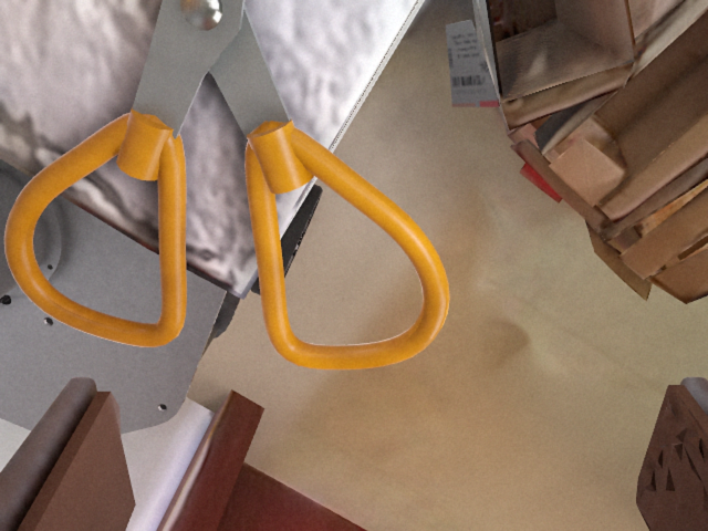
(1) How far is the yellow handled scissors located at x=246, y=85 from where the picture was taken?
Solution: 151 mm
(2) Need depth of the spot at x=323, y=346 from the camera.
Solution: 191 mm
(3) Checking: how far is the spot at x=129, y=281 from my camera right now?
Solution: 748 mm
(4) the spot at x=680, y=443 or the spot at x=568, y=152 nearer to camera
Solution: the spot at x=680, y=443
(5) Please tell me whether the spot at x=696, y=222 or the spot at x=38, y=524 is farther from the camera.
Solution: the spot at x=696, y=222
